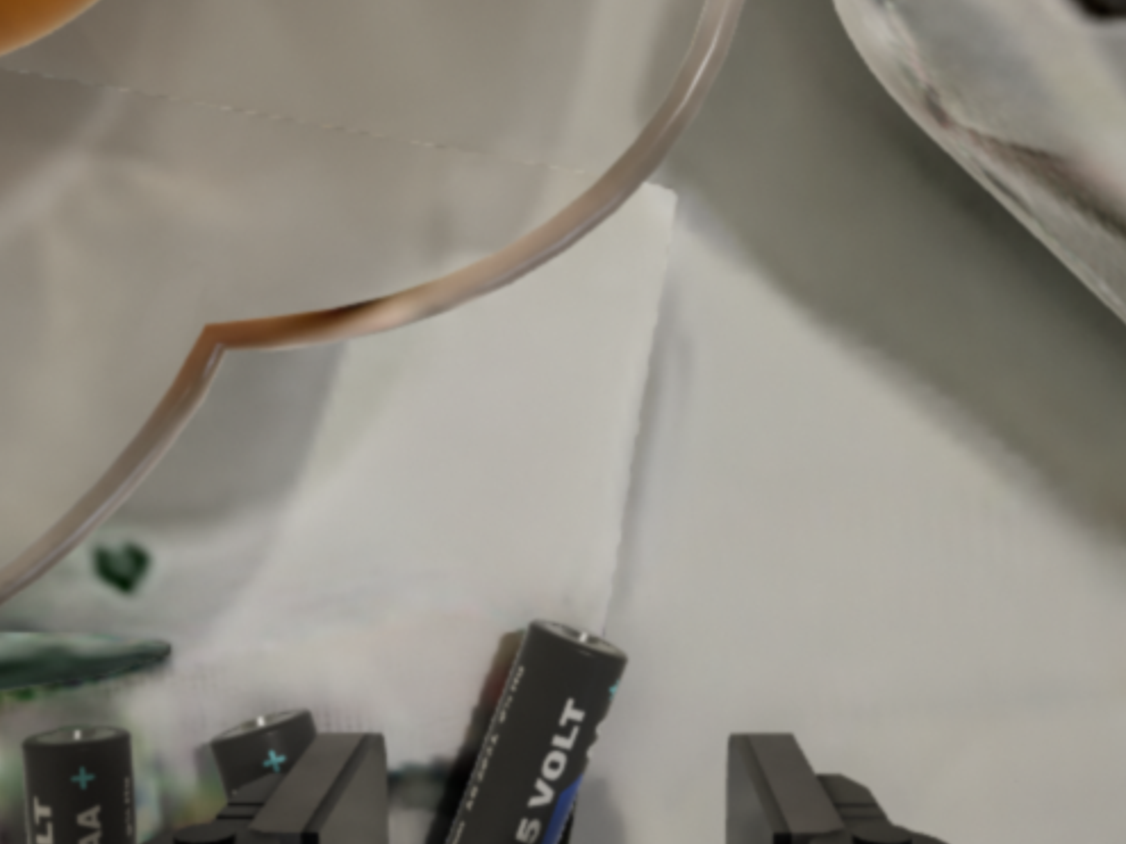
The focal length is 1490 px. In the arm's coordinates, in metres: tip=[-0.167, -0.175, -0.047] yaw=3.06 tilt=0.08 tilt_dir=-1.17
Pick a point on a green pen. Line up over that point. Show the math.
Green pen: at (71, 658)
Going straight down, the gripper lands at: (570, 772)
Error right in the image ≈ -0.066 m
Error up in the image ≈ 0.014 m
Image right, in the arm's axes = (cos(yaw), sin(yaw)) = (cos(3.06), sin(3.06)) = (-0.997, 0.082)
Image up, in the arm's axes = (-sin(yaw), cos(yaw)) = (-0.082, -0.997)
Move = error right × image right + error up × image up = -0.066 × (-0.997, 0.082) + 0.014 × (-0.082, -0.997) = (0.065, -0.019) m
New position = tip + move = (-0.167, -0.175) + (0.065, -0.019) = (-0.102, -0.194) m
Distance to move = √(0.065² + (-0.019)²) = 0.068 m
Lined up to begin with (within 0.02 m)? 0.068 ≥ 0.02, so no
